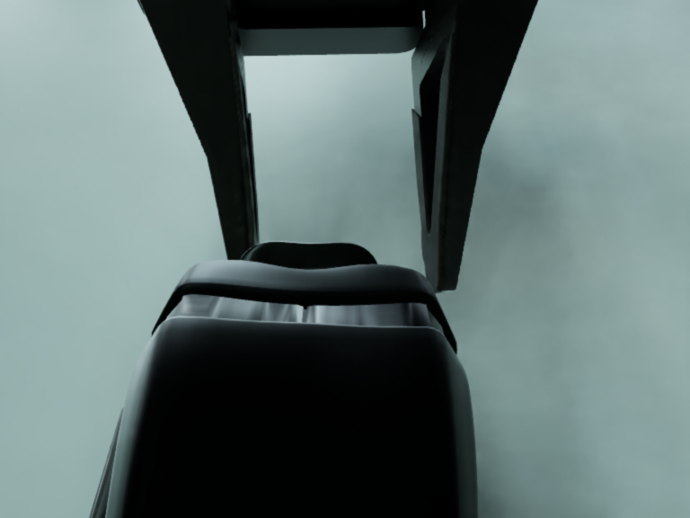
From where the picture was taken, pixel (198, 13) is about 157 mm away.
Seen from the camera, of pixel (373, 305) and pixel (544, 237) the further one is pixel (544, 237).
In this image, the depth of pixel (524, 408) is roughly 191 mm.
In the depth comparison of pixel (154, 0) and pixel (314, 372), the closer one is pixel (314, 372).
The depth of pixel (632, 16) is 410 mm.
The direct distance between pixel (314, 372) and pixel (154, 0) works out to 105 mm.
